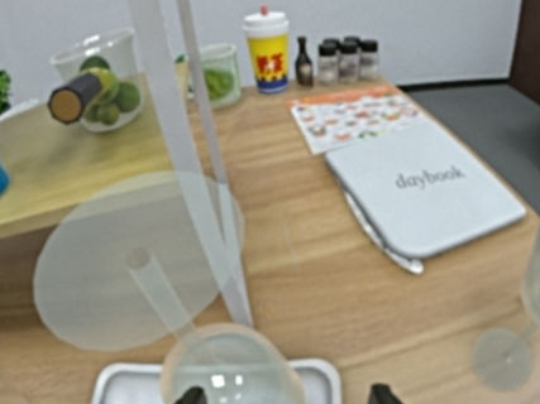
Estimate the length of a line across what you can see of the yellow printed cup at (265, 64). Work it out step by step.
Physical size ~ 6.8 cm
Opposite edges: (251, 66), (288, 62)
Size in the image = sqrt((288 - 251)**2 + (66 - 62)**2) = 37 px
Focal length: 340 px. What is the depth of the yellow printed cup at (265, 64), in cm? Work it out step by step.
Distance = focal length * physical size / size in the image = 340 * 6.8 / 37 = 62.5 cm
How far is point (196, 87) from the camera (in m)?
0.338
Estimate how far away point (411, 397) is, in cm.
22.0
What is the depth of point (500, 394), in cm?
20.7
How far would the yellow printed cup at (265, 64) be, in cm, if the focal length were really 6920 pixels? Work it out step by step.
Distance = focal length * physical size / size in the image = 6920 * 6.8 / 37 = 1271.8 cm
